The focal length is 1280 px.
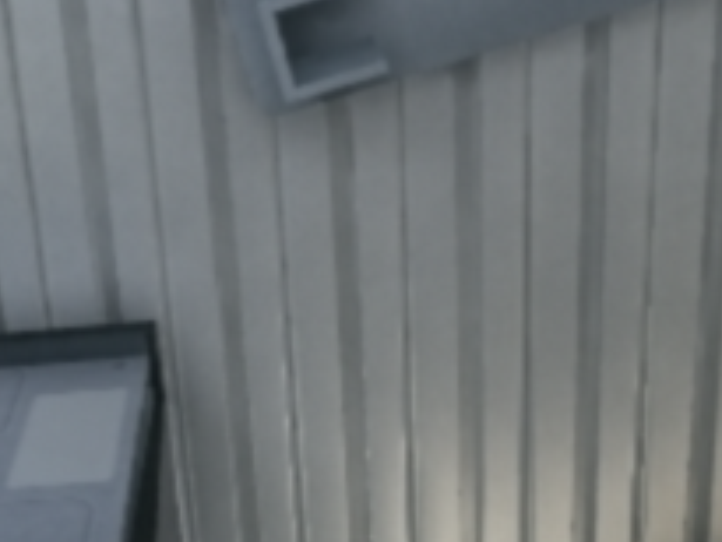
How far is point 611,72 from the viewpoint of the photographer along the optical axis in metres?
0.410

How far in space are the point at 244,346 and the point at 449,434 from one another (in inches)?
3.09

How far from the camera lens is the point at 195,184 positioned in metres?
0.410

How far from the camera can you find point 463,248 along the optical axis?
43.9 centimetres

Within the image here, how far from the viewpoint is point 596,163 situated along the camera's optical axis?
432 millimetres

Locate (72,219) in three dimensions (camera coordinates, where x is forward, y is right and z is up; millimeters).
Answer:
(410, -94, 17)

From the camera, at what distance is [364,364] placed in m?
0.438

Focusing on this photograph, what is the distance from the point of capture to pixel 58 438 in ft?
1.185

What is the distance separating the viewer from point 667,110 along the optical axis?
1.366 ft

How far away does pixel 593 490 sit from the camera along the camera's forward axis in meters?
0.467

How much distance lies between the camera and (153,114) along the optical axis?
1.314 feet

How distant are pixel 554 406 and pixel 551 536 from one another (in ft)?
0.171

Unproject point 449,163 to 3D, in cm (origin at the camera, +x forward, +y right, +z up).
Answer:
(41.5, 2.7, 3.4)

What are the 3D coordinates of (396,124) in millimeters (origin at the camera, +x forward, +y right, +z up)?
(410, 11, 46)
